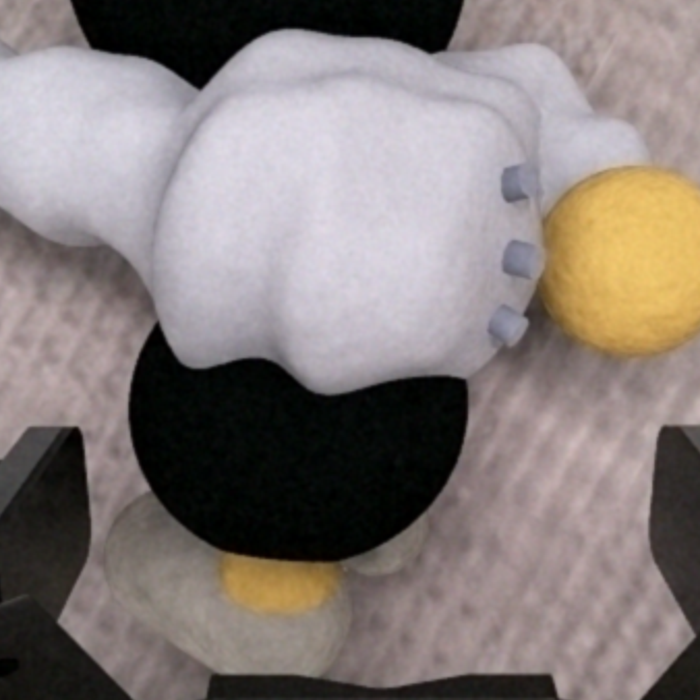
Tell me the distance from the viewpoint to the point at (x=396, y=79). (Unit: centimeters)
About 15.1 centimeters
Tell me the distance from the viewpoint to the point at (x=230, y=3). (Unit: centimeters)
About 15.6 centimeters
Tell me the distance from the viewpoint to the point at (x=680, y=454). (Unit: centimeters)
About 13.7 centimeters
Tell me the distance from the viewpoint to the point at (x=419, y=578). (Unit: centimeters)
About 21.9 centimeters
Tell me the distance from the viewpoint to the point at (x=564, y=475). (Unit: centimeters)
About 21.9 centimeters
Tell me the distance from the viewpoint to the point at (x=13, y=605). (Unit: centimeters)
About 8.9 centimeters
